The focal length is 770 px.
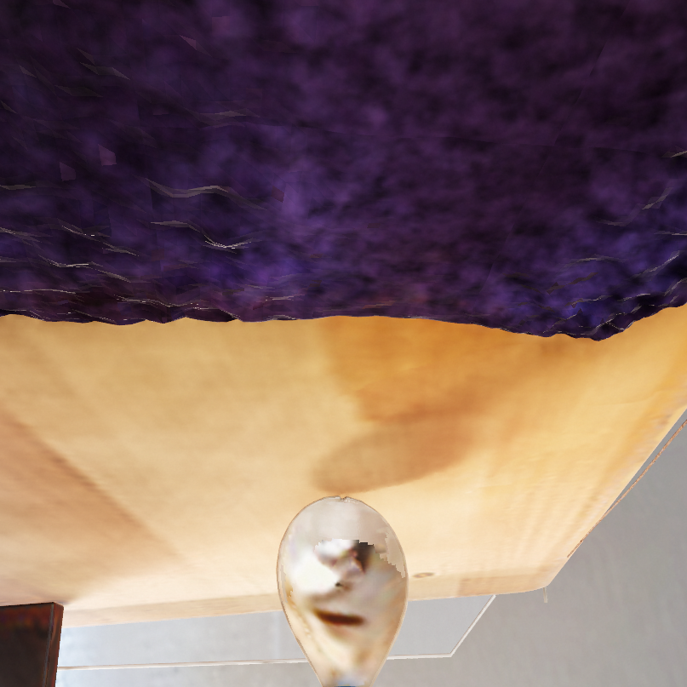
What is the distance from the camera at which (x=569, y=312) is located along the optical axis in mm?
95

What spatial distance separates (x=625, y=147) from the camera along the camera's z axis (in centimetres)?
7.1

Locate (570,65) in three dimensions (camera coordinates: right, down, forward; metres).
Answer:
(0.018, -0.022, 0.062)

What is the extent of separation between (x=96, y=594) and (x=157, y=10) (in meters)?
0.28

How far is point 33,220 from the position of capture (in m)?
0.07

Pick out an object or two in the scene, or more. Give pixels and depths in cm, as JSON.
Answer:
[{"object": "spoon", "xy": [363, 568], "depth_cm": 19.0}]

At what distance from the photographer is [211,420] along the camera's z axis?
151 mm

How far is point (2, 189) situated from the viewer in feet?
0.23

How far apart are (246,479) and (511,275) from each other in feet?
0.37

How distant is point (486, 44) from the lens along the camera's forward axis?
0.06m

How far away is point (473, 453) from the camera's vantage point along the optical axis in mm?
175

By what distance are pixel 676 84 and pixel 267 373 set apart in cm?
8.6

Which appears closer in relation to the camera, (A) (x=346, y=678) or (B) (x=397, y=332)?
(B) (x=397, y=332)

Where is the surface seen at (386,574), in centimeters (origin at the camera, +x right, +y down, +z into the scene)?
(1.1, 5.7, 18.7)

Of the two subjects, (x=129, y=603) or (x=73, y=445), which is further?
(x=129, y=603)

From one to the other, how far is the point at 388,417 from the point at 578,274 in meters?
0.07

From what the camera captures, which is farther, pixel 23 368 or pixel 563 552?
pixel 563 552

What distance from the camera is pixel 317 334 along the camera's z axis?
0.12 m
